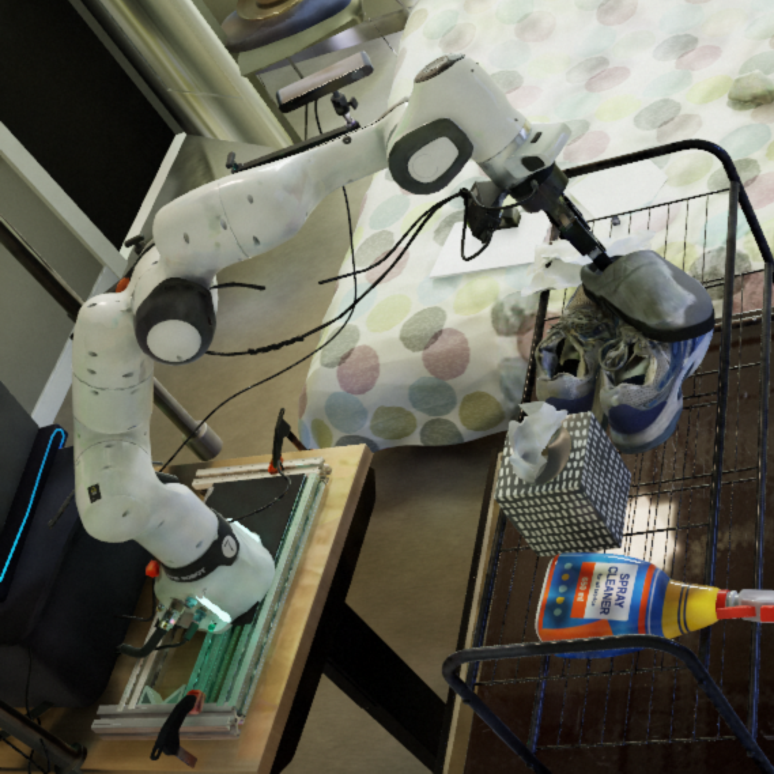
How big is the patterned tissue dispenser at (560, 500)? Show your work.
True size: about 17.8 cm
Opposite edges: (553, 554), (572, 413)
Size in pixels = sqrt((572 - 553)^2 + (554 - 413)^2) = 142 px
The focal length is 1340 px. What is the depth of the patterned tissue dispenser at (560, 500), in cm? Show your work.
Distance from the camera = focal length * true size / size in pixels = 1340 * 17.8 / 142 = 168.0 cm
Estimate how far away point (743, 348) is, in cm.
215.8
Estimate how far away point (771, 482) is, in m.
1.964
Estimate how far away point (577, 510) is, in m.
1.549
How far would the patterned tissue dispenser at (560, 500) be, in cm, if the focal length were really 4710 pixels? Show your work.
Distance from the camera = focal length * true size / size in pixels = 4710 * 17.8 / 142 = 590.4 cm
